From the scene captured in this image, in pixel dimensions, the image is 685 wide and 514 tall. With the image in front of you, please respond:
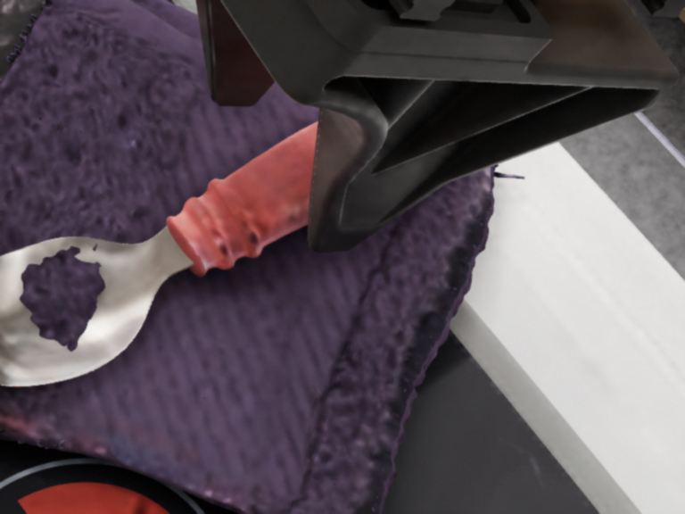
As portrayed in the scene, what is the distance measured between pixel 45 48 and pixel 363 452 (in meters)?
0.115

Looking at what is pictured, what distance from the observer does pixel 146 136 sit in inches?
15.44

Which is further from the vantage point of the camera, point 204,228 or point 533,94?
point 204,228

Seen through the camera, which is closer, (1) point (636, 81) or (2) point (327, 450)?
(1) point (636, 81)

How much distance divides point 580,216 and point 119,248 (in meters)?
0.105

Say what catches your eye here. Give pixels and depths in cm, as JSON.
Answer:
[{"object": "spoon", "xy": [259, 191], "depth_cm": 37.9}]

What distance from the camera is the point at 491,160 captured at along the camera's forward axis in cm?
34.3

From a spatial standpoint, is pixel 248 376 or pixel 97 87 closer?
pixel 248 376

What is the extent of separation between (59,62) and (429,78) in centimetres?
15.5

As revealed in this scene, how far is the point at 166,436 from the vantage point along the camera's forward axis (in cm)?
36.6

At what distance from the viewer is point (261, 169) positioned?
38.1cm

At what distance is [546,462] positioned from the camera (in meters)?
0.381

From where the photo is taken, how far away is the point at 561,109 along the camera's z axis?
0.333 meters

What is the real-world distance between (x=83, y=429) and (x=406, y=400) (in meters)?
0.065

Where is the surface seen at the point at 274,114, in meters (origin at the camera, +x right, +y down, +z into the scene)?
(-0.015, -0.031, 0.399)

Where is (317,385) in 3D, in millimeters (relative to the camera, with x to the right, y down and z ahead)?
(-5, 26, 373)

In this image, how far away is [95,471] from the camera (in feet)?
1.224

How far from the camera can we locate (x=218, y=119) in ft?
1.304
